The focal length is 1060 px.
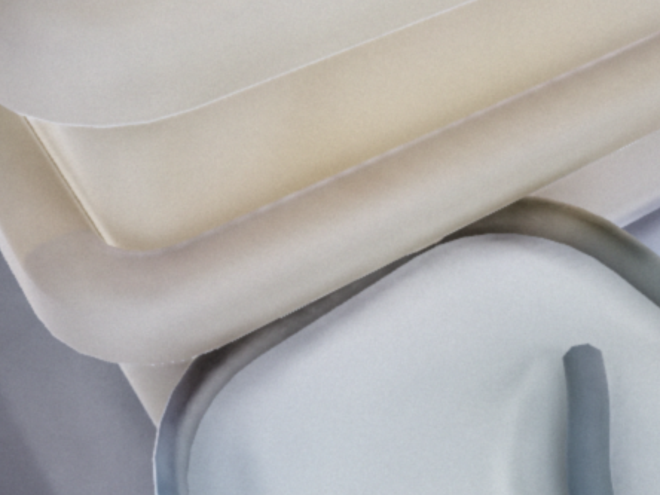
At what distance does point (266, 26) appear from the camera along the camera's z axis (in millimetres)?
146

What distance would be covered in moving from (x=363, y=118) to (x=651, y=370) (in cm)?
7.7

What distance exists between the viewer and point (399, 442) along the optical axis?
19.8cm

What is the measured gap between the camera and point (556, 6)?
197 millimetres

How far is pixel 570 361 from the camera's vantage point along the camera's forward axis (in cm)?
20.4

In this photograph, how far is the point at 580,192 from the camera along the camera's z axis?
25.3 centimetres

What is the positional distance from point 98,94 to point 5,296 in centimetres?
15.0

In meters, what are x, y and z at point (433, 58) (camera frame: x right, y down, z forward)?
(0.018, -0.034, 0.188)

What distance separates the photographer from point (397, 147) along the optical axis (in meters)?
0.203

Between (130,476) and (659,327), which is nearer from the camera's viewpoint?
(659,327)

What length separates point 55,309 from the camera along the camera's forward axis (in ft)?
0.614

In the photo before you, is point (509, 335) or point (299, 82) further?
point (509, 335)

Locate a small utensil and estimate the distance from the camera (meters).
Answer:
(587,489), 0.182 meters

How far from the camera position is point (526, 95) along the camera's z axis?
0.691 feet

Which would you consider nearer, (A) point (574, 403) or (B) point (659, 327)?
(A) point (574, 403)

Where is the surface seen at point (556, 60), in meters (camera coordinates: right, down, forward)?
(0.046, -0.038, 0.211)

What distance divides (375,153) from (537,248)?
0.050 meters

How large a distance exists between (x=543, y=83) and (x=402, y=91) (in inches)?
1.55
